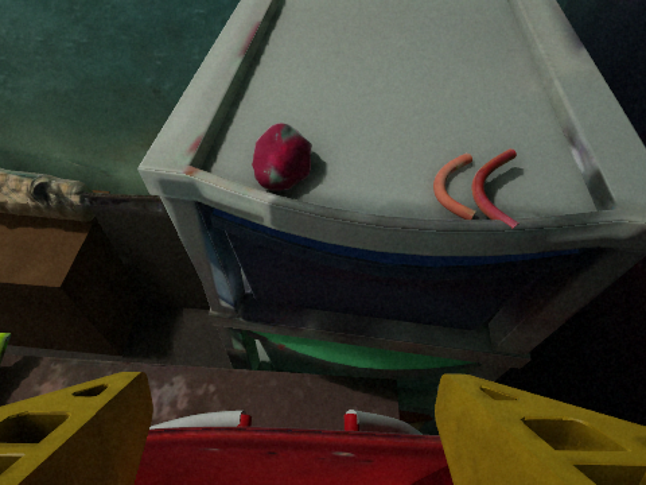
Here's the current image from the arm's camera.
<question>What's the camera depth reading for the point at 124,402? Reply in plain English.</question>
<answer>Close to 7.9 centimetres.</answer>
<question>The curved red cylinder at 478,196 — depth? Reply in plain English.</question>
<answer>Around 20.6 centimetres.</answer>
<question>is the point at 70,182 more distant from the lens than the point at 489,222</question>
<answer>Yep</answer>
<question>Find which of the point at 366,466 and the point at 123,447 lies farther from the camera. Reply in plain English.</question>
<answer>The point at 366,466 is the more distant one.</answer>
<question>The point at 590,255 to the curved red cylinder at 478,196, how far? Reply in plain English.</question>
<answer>approx 7.2 centimetres</answer>
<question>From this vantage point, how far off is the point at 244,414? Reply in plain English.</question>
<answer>20.5 centimetres from the camera.</answer>
